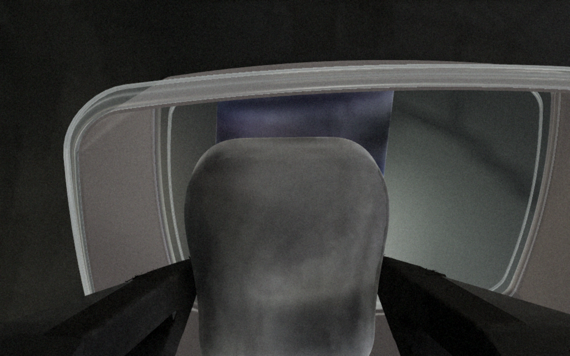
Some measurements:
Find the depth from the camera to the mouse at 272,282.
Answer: The scene depth at the mouse at 272,282 is 12.2 cm.
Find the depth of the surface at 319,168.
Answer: The scene depth at the surface at 319,168 is 12.0 cm.
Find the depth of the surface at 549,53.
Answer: The scene depth at the surface at 549,53 is 19.6 cm.
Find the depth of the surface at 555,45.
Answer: The scene depth at the surface at 555,45 is 19.5 cm.
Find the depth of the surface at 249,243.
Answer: The scene depth at the surface at 249,243 is 11.9 cm.
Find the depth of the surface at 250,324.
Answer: The scene depth at the surface at 250,324 is 12.9 cm.
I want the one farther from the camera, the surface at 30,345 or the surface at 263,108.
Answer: Of the surface at 30,345 and the surface at 263,108, the one sitting further away is the surface at 263,108.
